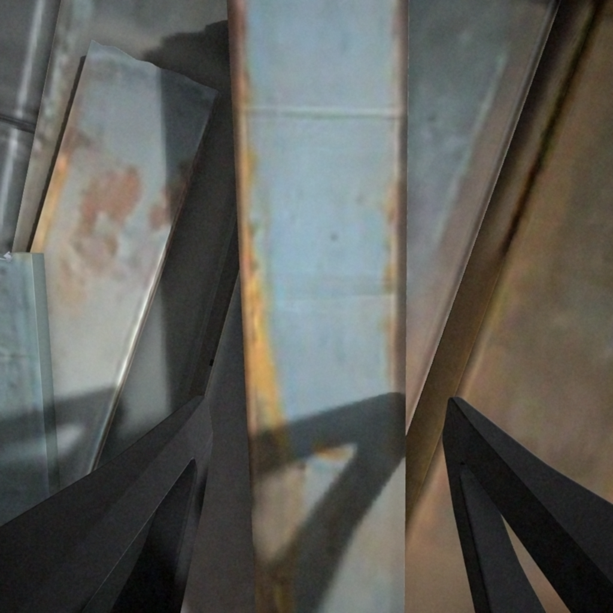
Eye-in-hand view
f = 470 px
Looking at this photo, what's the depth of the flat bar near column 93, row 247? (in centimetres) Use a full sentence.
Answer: The flat bar near column 93, row 247 sits 14.9 centimeters from the camera.
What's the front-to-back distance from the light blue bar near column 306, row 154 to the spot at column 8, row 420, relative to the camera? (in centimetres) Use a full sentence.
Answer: The distance from the camera to the spot at column 8, row 420 exceeds that to the light blue bar near column 306, row 154 by 3.7 centimeters.
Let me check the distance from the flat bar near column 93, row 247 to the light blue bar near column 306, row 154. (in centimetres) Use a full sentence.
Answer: The distance separating the flat bar near column 93, row 247 and the light blue bar near column 306, row 154 is roughly 7.8 centimeters.
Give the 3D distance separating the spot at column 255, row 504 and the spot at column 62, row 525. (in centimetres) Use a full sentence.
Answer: distance from the spot at column 255, row 504 to the spot at column 62, row 525 is roughly 7.4 centimeters
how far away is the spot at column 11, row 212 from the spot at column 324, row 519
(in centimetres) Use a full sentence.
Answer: A string stretched from the spot at column 324, row 519 to the spot at column 11, row 212 would measure 17.1 centimeters.
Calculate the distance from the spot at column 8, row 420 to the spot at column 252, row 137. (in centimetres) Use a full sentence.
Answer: The spot at column 8, row 420 and the spot at column 252, row 137 are 12.0 centimeters apart.
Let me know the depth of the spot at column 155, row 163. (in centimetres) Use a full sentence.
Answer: The camera is separated from the spot at column 155, row 163 by 14.4 centimeters.
